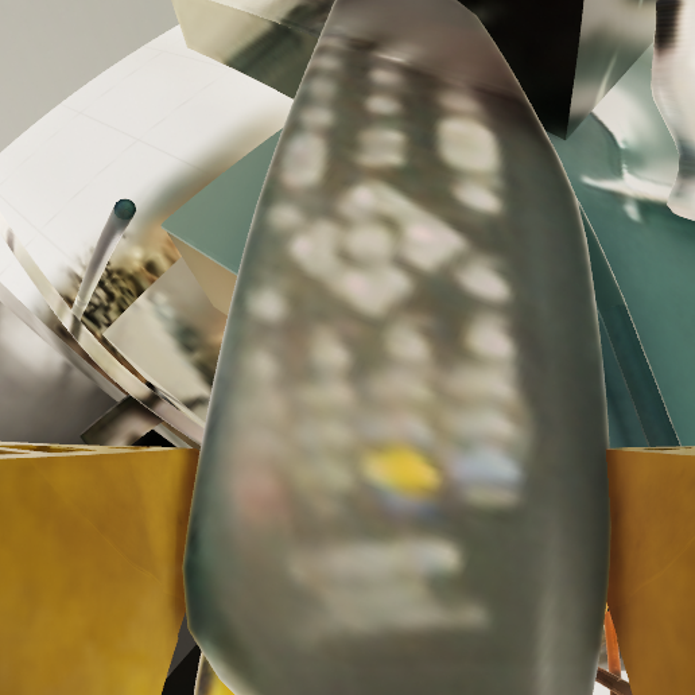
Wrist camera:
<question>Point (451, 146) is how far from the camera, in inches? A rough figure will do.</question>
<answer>Somewhere near 3 inches.</answer>
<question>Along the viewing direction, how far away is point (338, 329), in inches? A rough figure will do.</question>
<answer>It's 3 inches away.</answer>
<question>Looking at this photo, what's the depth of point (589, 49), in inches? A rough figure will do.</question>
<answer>Looks like 4 inches.</answer>
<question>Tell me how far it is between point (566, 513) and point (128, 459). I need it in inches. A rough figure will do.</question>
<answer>Straight line: 2 inches.</answer>
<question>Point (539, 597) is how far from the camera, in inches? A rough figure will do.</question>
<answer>Depth: 2 inches.</answer>
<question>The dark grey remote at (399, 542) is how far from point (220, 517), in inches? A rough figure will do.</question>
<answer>1 inch or so.</answer>
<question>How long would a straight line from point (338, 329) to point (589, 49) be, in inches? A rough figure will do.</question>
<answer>approx 4 inches</answer>
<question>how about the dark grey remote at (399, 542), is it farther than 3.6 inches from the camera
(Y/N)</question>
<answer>N</answer>
